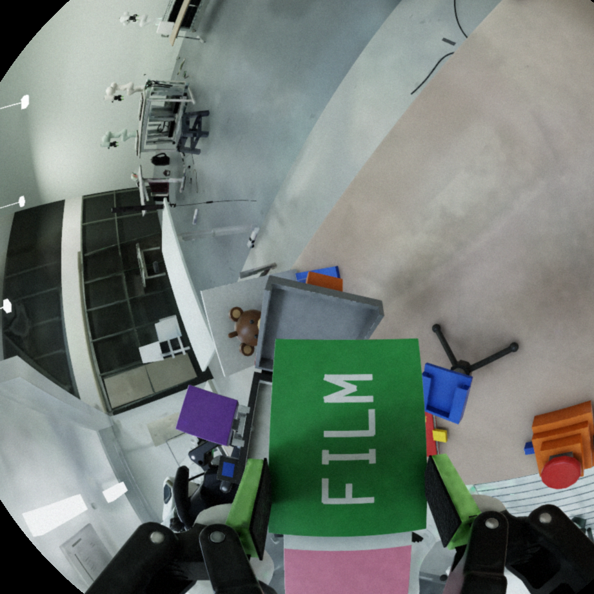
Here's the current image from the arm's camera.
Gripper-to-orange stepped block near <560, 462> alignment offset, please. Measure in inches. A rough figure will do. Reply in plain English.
Adjust 11 in right and 5 in down.
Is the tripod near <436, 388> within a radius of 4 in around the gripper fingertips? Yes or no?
No
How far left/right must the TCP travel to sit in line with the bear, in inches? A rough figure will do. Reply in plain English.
Best guess: 6 in left.
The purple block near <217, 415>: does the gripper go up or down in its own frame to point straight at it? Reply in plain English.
Move the gripper down.
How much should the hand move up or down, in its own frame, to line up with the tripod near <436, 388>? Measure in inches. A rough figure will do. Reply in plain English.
It's 2 in down.
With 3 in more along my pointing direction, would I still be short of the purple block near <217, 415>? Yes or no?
Yes
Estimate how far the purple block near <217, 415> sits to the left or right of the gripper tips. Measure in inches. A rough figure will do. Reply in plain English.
Best guess: 4 in left.
